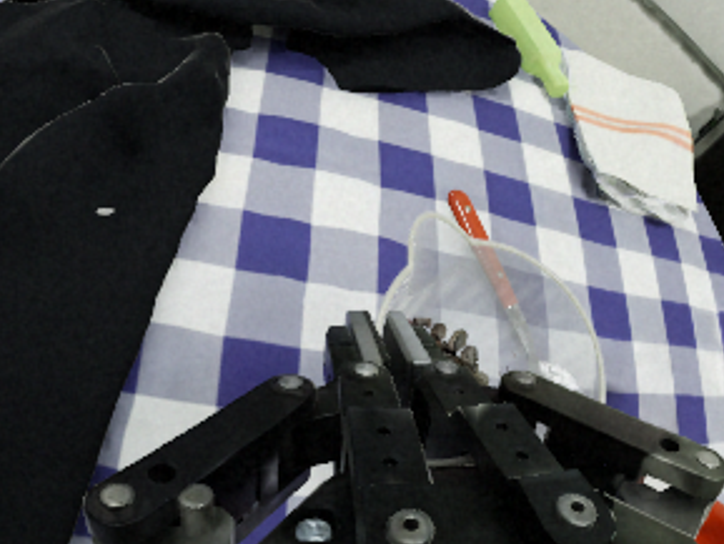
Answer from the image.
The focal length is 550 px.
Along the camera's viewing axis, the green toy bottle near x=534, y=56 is 47.0 cm out.
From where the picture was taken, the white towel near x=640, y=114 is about 48.6 cm away.
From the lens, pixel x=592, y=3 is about 126.7 cm away.
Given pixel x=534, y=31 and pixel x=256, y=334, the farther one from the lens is pixel x=534, y=31.
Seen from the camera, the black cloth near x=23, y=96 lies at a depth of 27.5 cm.
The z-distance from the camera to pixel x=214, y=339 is 28.7 cm.
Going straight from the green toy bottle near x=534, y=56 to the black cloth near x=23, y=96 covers 42.6 cm.
